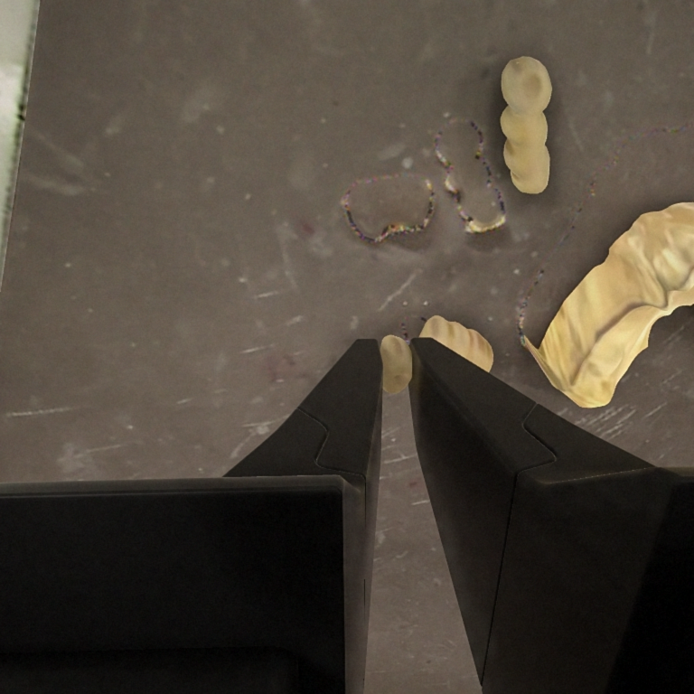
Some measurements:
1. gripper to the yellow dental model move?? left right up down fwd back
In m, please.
It's 0.054 metres to the right, 0.003 metres up and 0.018 metres forward.
